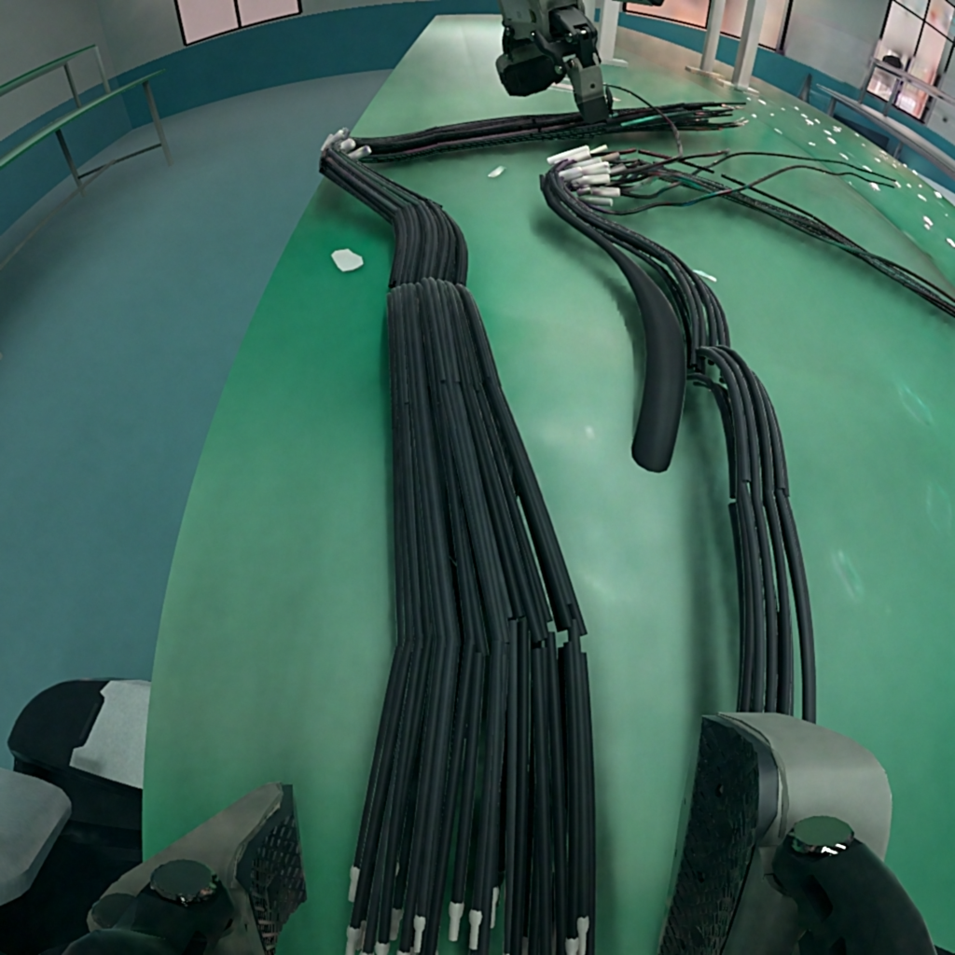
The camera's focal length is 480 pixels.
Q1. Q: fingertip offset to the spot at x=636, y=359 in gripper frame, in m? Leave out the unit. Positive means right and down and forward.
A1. (0.067, -0.134, 0.098)

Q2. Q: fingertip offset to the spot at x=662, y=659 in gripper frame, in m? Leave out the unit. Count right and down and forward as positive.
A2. (0.053, -0.020, 0.045)

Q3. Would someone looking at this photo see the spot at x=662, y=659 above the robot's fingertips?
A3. yes

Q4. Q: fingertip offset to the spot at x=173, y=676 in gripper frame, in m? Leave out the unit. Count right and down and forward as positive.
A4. (-0.100, -0.010, 0.041)

